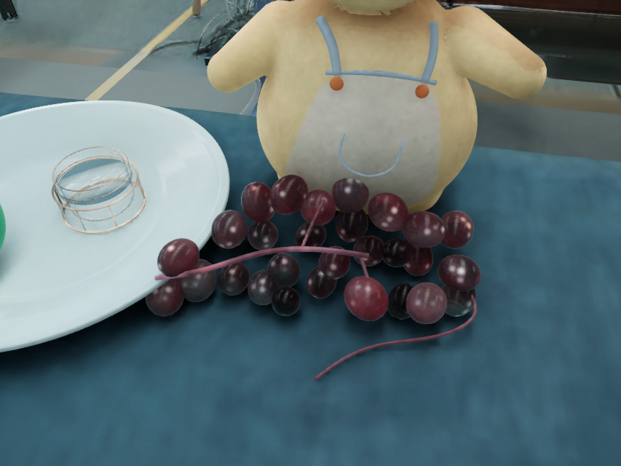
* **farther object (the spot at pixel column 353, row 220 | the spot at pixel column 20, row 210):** spot at pixel column 20, row 210
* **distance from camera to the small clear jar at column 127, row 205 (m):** 0.278
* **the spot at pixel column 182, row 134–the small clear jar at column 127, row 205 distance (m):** 0.069
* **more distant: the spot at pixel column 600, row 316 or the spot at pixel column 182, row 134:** spot at pixel column 182, row 134
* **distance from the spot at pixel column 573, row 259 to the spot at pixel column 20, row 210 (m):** 0.311
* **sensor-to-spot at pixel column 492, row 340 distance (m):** 0.234
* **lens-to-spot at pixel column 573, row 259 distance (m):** 0.268
